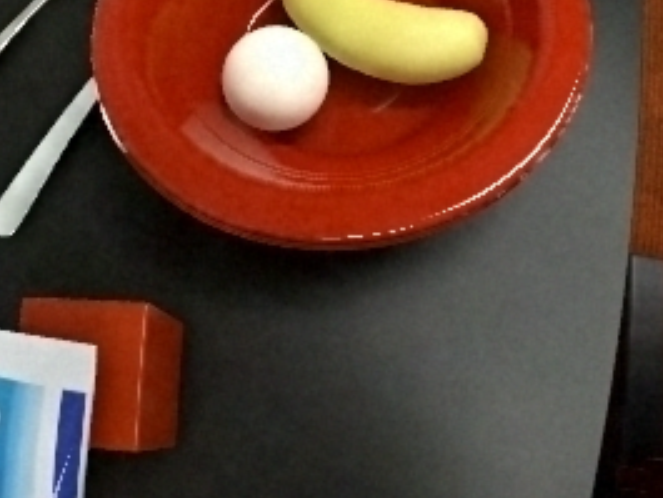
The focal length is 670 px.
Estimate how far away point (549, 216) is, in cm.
26.0
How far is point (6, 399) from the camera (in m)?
0.184
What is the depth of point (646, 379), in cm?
94.6
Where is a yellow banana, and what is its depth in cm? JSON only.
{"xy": [384, 36], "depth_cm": 22.2}
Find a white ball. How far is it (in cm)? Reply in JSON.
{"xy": [273, 78], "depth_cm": 21.6}
